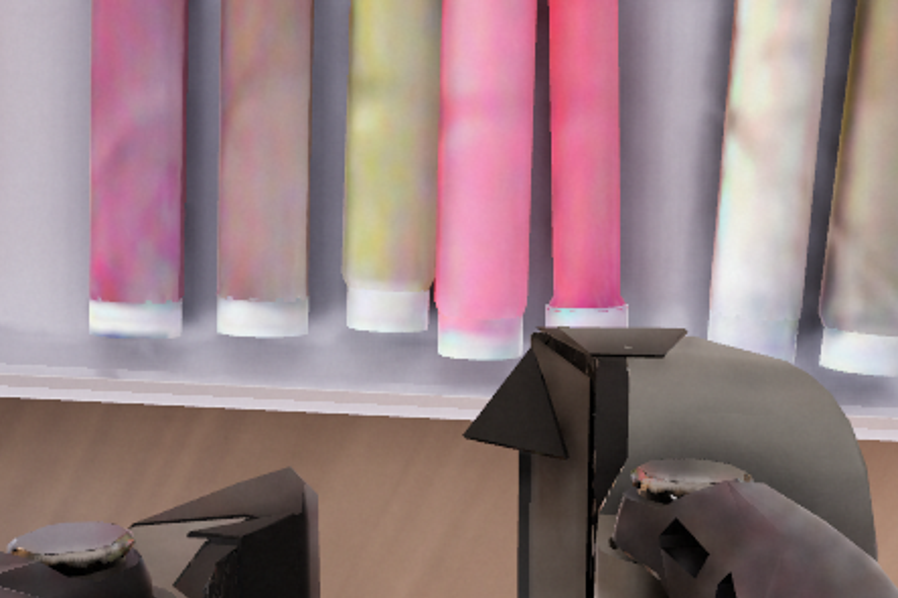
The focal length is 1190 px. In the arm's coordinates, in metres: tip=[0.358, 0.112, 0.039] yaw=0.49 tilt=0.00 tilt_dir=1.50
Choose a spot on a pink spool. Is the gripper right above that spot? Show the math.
Pink spool: pixel (499, 268)
Going straight down, the gripper lands at: (452, 425)
Gap right in the image: about 0.010 m
Gap up in the image: about 0.031 m
Image right, in the arm's axes = (cos(yaw), sin(yaw)) = (cos(0.49), sin(0.49)) = (0.882, 0.471)
Image up, in the arm's axes = (-sin(yaw), cos(yaw)) = (-0.471, 0.882)
Move = gap right * image right + gap up * image up = 0.010 * (0.882, 0.471) + 0.031 * (-0.471, 0.882) = (-0.006, 0.032) m
Goal = tip + move = (0.358, 0.112) + (-0.006, 0.032) = (0.352, 0.144) m
Distance to move = sqrt((-0.006)^2 + 0.032^2) = 0.033 m
Lined up (within 0.02 m)? 0.033 >= 0.02, so no
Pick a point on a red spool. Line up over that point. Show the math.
Red spool: pixel (594, 57)
Going straight down, the gripper lands at: (452, 425)
Gap right in the image: about 0.023 m
Gap up in the image: about 0.060 m
Image right, in the arm's axes = (cos(yaw), sin(yaw)) = (cos(0.49), sin(0.49)) = (0.882, 0.471)
Image up, in the arm's axes = (-sin(yaw), cos(yaw)) = (-0.471, 0.882)
Move = gap right * image right + gap up * image up = 0.023 * (0.882, 0.471) + 0.060 * (-0.471, 0.882) = (-0.008, 0.064) m
Goal = tip + move = (0.358, 0.112) + (-0.008, 0.064) = (0.350, 0.176) m
Distance to move = sqrt((-0.008)^2 + 0.064^2) = 0.064 m
Already lined up (within 0.02 m)? 0.064 >= 0.02, so no
